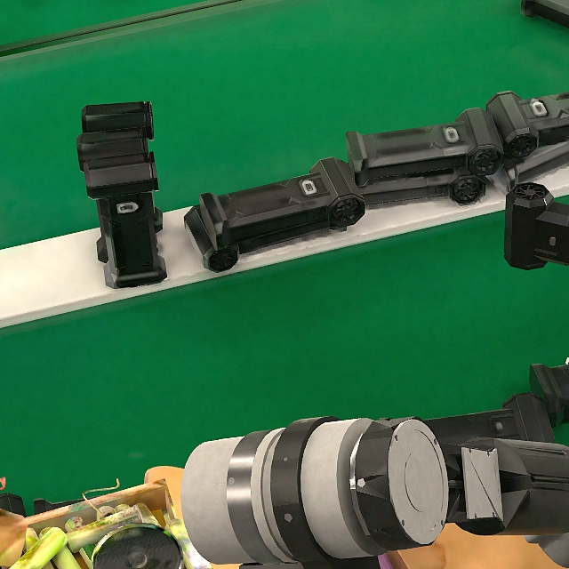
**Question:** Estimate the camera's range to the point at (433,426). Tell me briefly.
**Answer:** 1.69 metres from the camera.

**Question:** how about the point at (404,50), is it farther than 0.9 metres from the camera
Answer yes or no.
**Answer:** Yes

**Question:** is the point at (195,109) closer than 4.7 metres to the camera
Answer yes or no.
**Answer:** Yes

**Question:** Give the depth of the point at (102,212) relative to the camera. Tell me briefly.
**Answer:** 1.79 metres or so.

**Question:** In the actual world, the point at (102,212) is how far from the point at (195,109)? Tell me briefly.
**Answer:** Somewhere around 0.32 metres.

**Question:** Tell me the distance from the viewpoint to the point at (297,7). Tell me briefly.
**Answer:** Estimated at 2.20 metres.

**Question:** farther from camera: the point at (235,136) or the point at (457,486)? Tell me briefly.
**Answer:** The point at (235,136).

